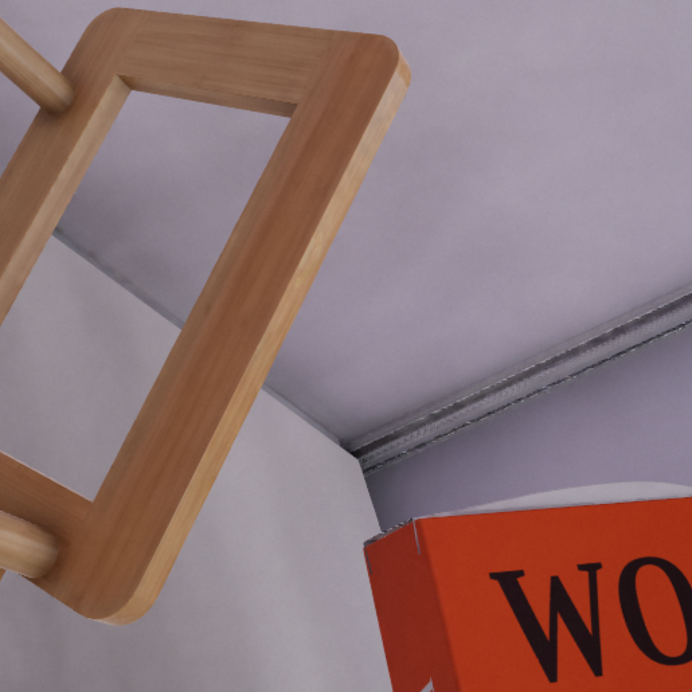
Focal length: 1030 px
Prompt: Work out which of pixel (356,206) and pixel (218,454) is closer to the camera.
Response: pixel (218,454)

Prompt: Is pixel (425,401) further back in the scene than pixel (556,536)?
Response: yes

Prompt: Camera distance of the wooden shelf located at (266,280) (millimeters)? Number only.
Response: 313

Prompt: Is pixel (66,641) more remote from the camera than pixel (332,66)?
Response: yes

Prompt: i need the depth for pixel (23,488)
Answer in millimeters. Number only.
Response: 322

